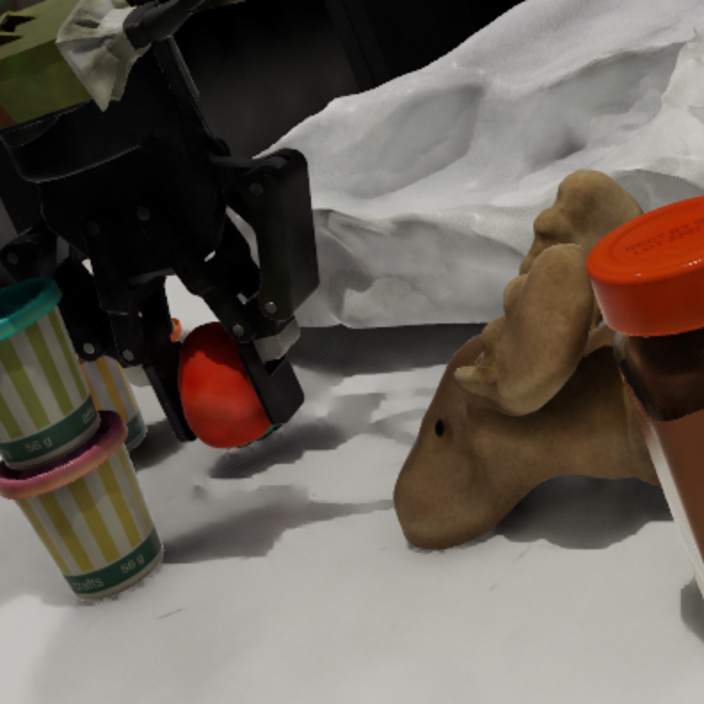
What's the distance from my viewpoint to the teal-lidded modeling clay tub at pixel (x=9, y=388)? 48.6 cm
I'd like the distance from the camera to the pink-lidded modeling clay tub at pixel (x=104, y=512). 50.7 cm
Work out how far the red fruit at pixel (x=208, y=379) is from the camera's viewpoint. 55.4 cm
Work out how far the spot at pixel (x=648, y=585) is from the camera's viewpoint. 39.8 cm
